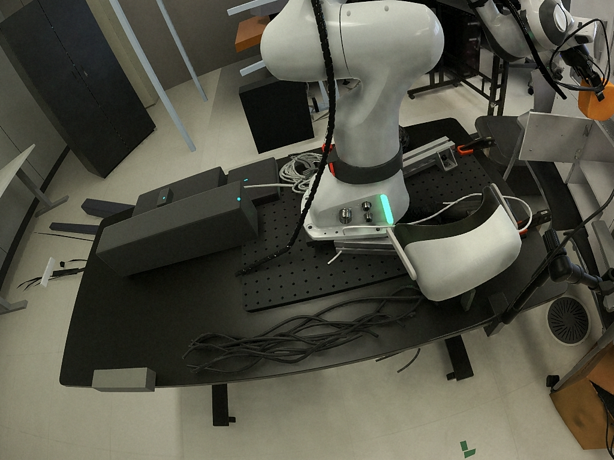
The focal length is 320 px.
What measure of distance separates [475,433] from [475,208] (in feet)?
2.974

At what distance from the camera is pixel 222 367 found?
21.83 inches

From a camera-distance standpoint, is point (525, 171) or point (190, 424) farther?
point (525, 171)

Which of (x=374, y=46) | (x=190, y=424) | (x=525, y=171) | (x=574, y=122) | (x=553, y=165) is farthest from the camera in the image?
(x=525, y=171)

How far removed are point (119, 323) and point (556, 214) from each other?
1.397 m

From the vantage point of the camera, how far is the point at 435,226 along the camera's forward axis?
0.425m

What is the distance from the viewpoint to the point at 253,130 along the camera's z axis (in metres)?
2.065

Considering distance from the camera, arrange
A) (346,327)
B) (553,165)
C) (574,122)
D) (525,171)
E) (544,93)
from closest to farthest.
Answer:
1. (346,327)
2. (574,122)
3. (544,93)
4. (553,165)
5. (525,171)

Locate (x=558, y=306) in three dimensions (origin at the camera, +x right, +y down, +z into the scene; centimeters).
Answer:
(112.0, 34.0, 106.7)

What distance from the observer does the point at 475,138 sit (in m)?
1.753

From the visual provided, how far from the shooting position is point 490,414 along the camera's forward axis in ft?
3.000

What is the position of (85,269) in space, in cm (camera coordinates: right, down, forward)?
(-71.6, 12.7, 84.3)

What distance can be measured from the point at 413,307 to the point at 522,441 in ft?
3.111

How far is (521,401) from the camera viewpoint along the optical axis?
89.9 centimetres

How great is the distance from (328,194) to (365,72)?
9.50 inches

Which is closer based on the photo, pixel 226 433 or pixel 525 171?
pixel 226 433

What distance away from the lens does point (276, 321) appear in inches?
23.22

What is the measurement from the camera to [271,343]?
0.547 metres

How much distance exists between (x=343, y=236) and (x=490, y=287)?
0.299 meters

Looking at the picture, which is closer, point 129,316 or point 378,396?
point 129,316

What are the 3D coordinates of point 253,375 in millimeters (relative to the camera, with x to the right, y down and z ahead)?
(-98, 267, 532)

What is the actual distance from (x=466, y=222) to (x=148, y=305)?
2.308 ft

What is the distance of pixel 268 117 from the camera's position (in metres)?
2.005
